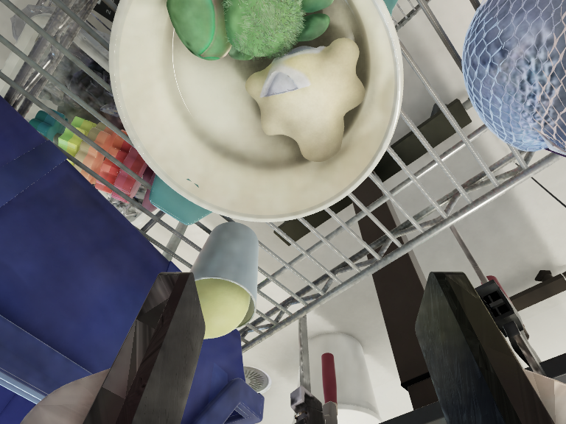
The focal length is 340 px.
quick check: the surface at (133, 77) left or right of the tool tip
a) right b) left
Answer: b
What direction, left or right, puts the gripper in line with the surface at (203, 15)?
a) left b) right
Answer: a
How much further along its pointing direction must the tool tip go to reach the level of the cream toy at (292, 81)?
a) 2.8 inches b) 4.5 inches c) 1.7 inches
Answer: b
